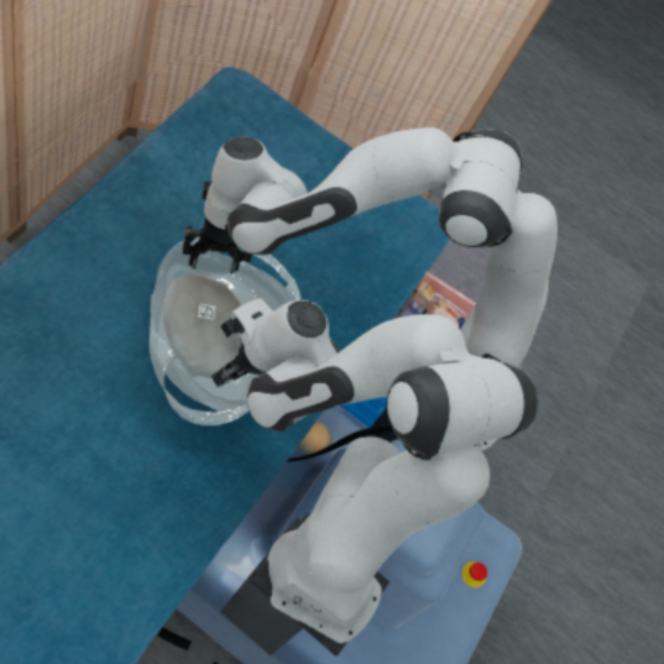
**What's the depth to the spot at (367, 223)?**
It's about 2.24 m away.

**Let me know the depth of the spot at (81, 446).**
Approximately 1.81 m.

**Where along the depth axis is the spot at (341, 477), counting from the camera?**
Somewhere near 1.52 m.

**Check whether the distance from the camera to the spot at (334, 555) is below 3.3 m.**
yes

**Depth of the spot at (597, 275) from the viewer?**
Roughly 3.31 m from the viewpoint.

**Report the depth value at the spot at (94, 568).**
The spot at (94, 568) sits about 1.71 m away.

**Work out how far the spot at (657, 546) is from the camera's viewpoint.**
2.87 m.

